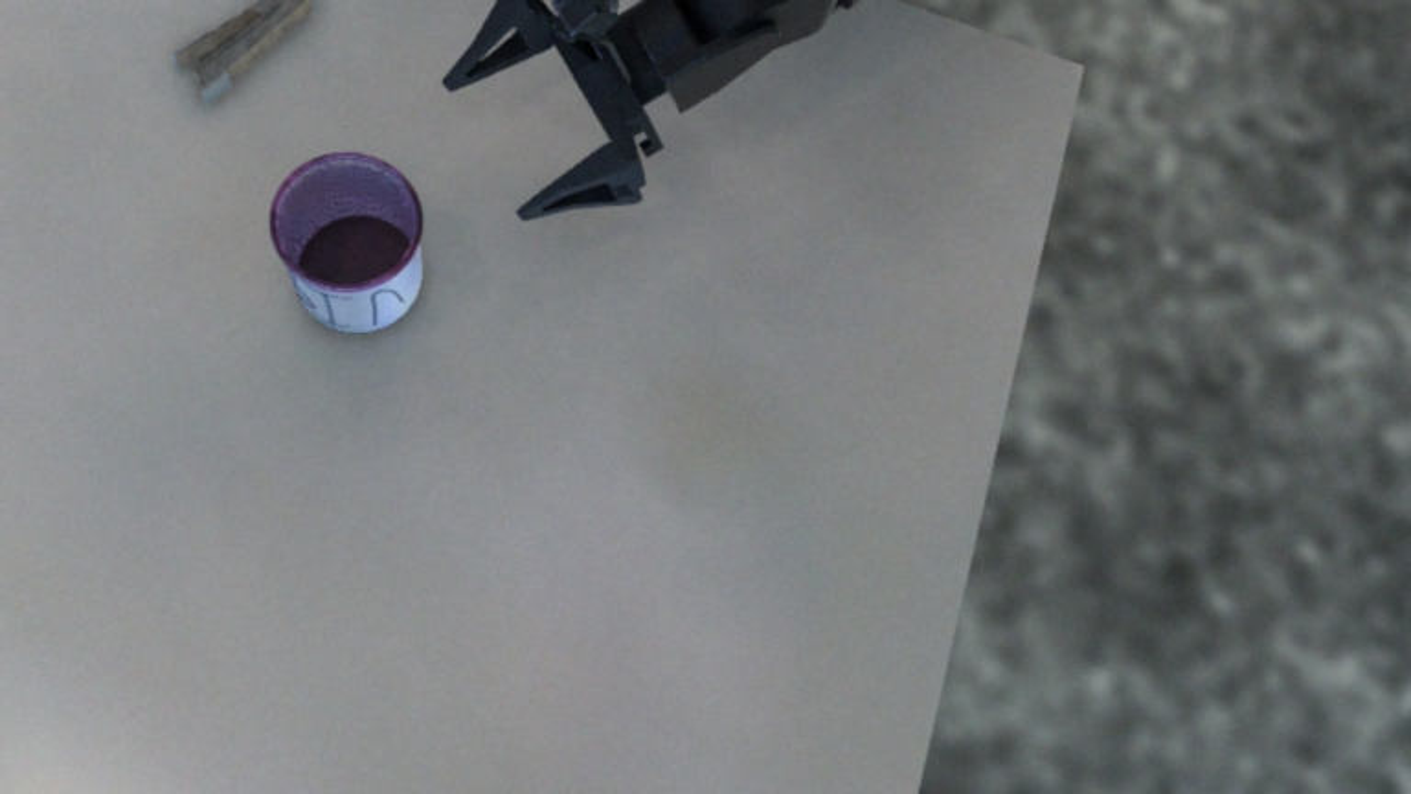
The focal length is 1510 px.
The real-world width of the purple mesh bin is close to 8.5 cm.
